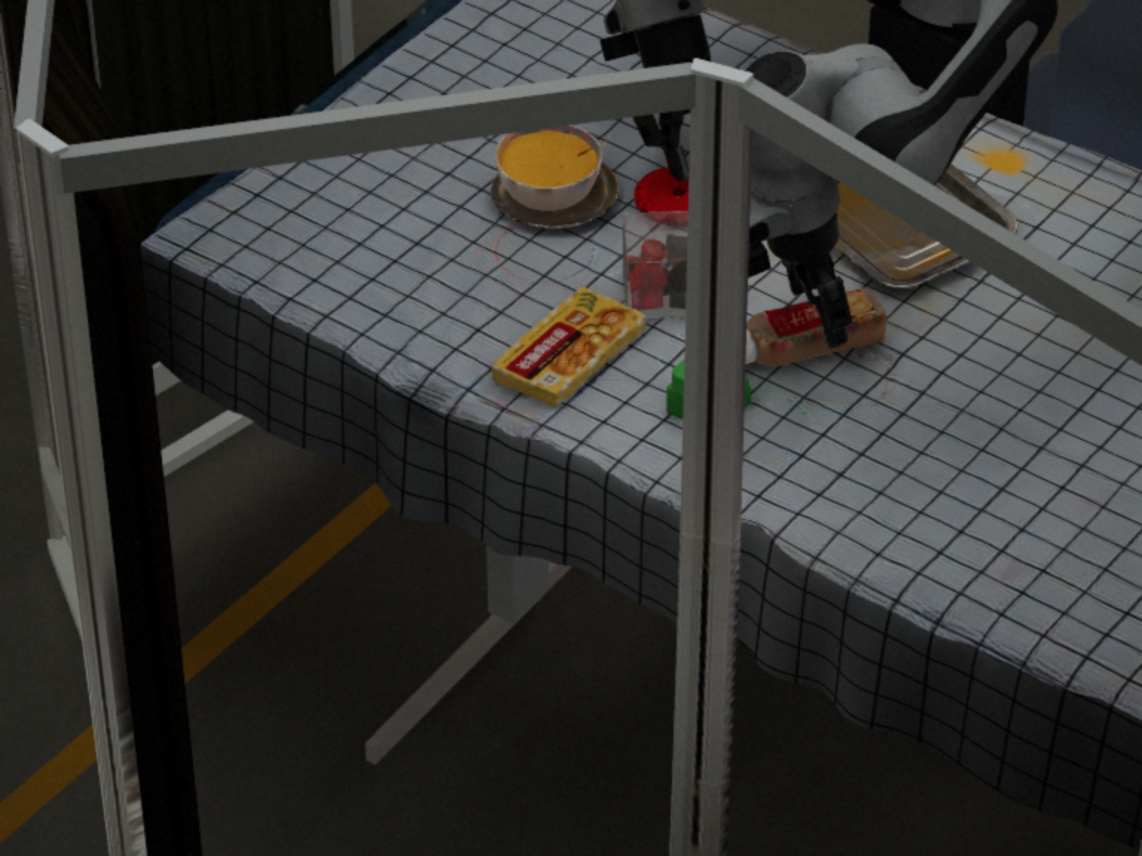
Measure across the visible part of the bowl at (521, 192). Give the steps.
Real size ≈ 11.6 cm
Opposite edges: (499, 176), (602, 162)
Size in the image = sqrt((602 - 499)^2 + (176 - 162)^2) = 104 px
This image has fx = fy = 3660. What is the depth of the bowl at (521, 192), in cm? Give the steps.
Distance from the camera = focal length * real size / size in the image = 3660 * 11.6 / 104 = 408.2 cm
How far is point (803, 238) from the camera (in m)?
3.67
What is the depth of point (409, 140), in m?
2.93
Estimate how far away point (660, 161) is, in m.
4.06
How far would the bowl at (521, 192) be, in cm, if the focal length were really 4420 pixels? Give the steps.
Distance from the camera = focal length * real size / size in the image = 4420 * 11.6 / 104 = 493.0 cm
